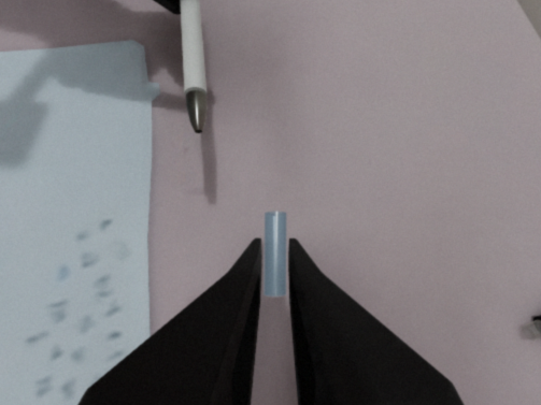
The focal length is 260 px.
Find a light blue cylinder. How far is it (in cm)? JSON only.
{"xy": [271, 228], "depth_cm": 10.7}
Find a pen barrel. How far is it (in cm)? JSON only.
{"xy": [189, 49], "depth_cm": 10.4}
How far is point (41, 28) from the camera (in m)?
0.195
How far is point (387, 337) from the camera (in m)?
0.049
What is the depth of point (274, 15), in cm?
21.7
